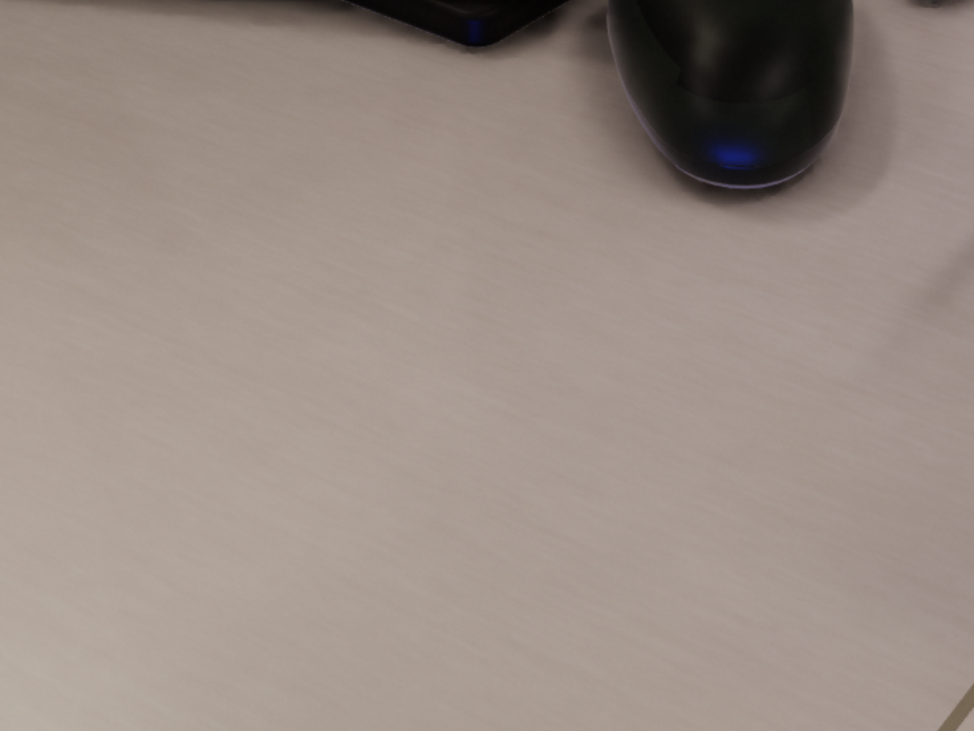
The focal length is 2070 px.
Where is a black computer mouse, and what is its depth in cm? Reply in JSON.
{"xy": [745, 15], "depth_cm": 50.1}
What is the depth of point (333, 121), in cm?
53.6
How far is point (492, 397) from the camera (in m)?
0.442
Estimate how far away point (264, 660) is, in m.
0.381
